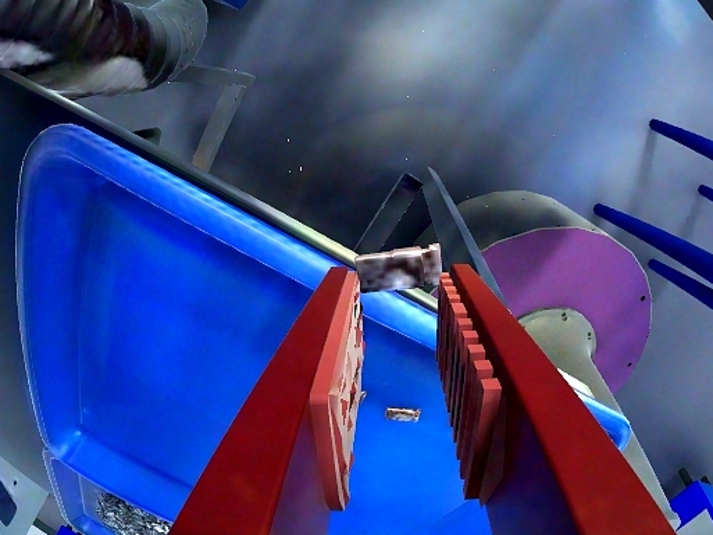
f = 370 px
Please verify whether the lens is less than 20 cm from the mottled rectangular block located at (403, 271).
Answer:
Yes
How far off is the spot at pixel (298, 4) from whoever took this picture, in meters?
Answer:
About 0.672 m
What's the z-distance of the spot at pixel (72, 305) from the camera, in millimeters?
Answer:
About 158 mm
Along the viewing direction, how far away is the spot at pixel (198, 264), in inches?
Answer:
About 5.8 in
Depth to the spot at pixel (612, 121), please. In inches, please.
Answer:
About 28.5 in
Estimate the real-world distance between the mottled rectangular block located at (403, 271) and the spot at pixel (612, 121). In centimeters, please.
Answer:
About 98.0 cm
